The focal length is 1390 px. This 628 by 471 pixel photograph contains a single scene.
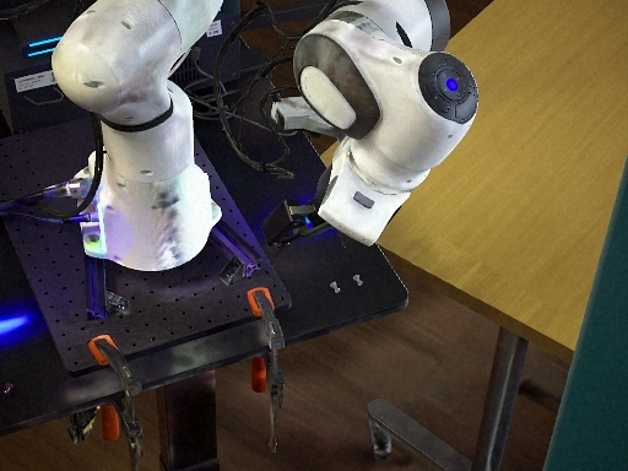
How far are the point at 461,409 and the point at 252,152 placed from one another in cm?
108.6

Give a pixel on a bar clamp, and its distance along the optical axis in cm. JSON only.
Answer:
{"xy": [268, 367], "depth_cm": 180.1}

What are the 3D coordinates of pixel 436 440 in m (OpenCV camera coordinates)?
(0.239, 0.403, 2.720)

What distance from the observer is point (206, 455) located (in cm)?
201.9

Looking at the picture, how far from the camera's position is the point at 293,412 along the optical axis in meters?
2.888

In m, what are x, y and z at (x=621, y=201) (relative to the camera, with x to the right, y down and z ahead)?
(0.075, -0.008, 0.339)

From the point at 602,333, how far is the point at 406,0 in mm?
1017

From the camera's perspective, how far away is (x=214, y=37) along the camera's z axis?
2067 mm

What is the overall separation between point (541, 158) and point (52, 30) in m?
0.859

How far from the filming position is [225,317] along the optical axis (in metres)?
1.784

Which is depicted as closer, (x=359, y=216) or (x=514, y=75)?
(x=359, y=216)

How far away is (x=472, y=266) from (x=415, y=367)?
85.4 cm

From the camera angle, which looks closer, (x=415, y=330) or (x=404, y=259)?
(x=404, y=259)

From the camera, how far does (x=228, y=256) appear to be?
72.79 inches

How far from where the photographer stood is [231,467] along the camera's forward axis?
278.6 cm

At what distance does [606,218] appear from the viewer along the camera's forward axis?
225.3 centimetres

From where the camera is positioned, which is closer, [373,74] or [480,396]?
[373,74]

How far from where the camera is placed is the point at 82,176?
188.9 cm
